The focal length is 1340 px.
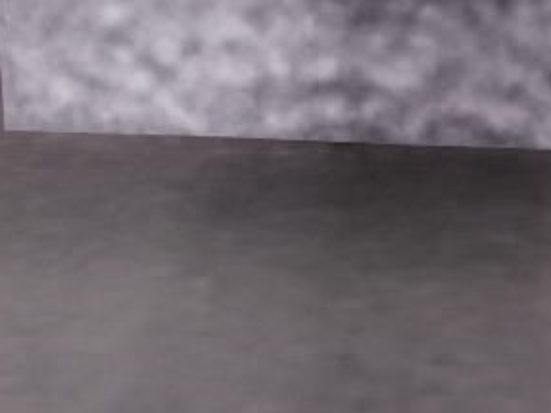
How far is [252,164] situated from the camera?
13.8cm

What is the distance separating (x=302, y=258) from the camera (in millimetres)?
116

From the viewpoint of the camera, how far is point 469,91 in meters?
0.140

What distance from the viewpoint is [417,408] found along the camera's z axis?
0.305 feet

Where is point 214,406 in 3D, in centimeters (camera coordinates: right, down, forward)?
(-0.4, 1.4, 9.4)

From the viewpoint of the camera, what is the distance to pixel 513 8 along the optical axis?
0.446 feet

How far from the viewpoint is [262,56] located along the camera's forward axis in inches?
5.59

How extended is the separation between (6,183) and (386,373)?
5.3 cm

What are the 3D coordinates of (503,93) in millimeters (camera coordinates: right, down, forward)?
(24, -12, 140)

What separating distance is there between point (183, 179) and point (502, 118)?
0.034 metres

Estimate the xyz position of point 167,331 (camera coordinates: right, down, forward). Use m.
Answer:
(-0.008, 0.010, 0.104)

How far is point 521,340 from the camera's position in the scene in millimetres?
102

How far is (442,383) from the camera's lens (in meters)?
0.096

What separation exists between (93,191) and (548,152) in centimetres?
4.7

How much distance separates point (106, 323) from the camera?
4.15 inches
